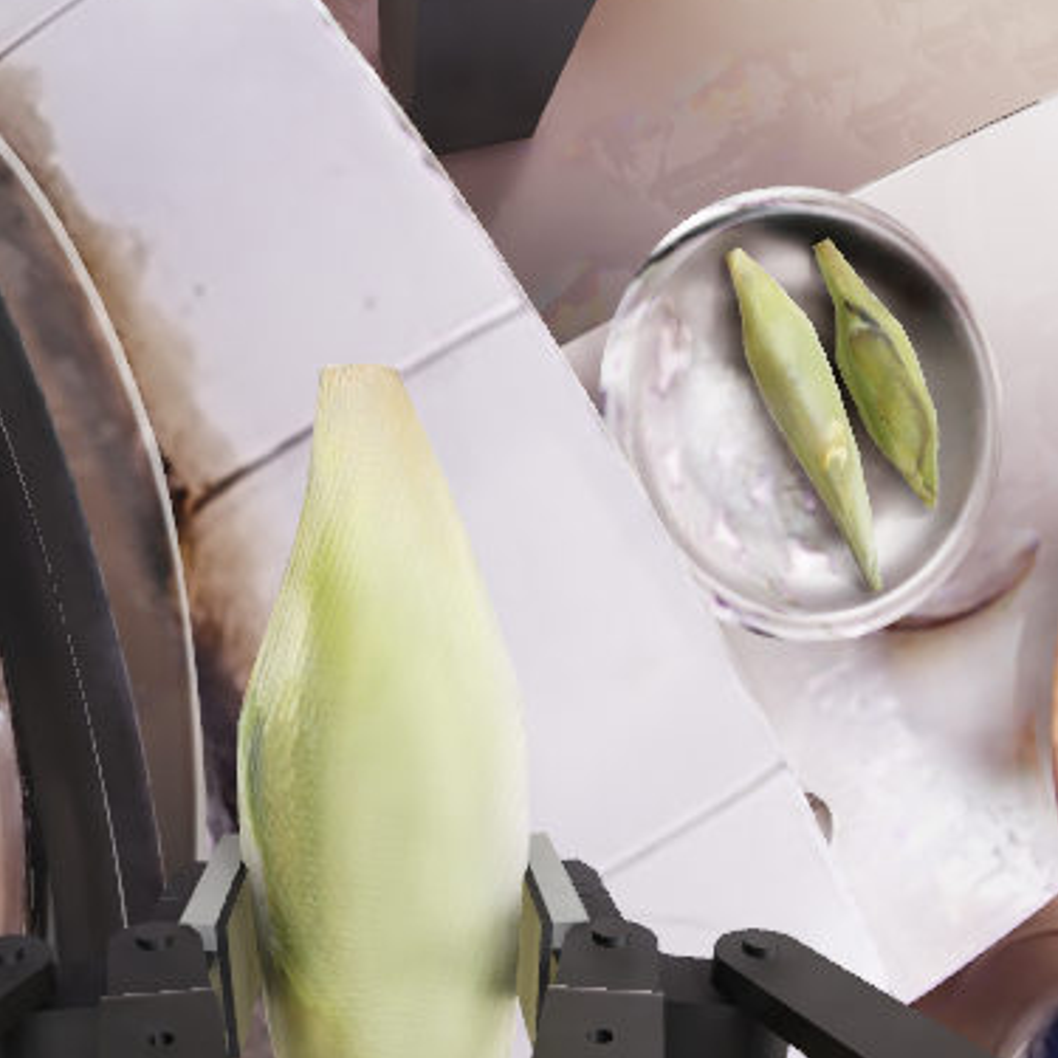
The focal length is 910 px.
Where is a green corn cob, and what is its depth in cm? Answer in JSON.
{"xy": [438, 791], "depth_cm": 11.5}
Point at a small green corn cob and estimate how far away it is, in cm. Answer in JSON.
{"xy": [878, 354], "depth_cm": 48.7}
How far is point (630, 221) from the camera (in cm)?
92.6
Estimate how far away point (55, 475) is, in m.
0.181
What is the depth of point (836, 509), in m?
0.519
